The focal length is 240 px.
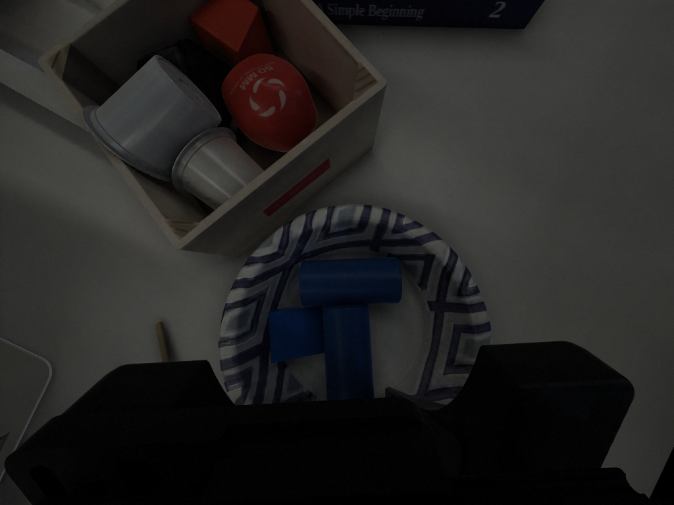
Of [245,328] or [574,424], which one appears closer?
[574,424]

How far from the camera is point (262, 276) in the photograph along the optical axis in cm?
14.3

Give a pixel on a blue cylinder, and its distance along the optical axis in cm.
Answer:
(356, 383), 13.4 cm

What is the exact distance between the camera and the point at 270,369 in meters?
0.149

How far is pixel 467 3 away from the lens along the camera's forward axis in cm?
16.9

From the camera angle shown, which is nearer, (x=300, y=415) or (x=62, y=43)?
(x=300, y=415)

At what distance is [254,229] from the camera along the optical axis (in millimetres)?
151

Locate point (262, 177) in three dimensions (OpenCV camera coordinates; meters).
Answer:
(-0.036, -0.036, 0.115)

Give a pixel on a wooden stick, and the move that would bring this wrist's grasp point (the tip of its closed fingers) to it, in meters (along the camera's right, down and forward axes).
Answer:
[160, 331], offset (-0.128, -0.031, 0.023)

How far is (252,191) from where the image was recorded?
4.52 inches

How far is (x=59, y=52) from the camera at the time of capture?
0.411 feet

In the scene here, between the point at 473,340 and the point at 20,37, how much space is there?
0.395 m

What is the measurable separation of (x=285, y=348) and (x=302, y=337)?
0.46 inches

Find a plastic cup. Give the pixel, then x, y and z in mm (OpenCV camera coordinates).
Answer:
[145,124], at (-93, -62, 116)

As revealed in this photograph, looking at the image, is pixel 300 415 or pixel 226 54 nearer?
pixel 300 415

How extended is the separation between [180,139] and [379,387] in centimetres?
19.0

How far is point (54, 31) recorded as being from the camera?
0.617ft

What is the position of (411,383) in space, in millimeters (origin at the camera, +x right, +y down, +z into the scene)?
(48, 84, 153)

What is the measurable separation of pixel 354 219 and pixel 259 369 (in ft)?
0.347

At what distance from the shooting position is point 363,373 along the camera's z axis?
13.6 cm

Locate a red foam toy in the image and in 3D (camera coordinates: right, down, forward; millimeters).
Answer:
(255, 88), at (-45, -89, 130)
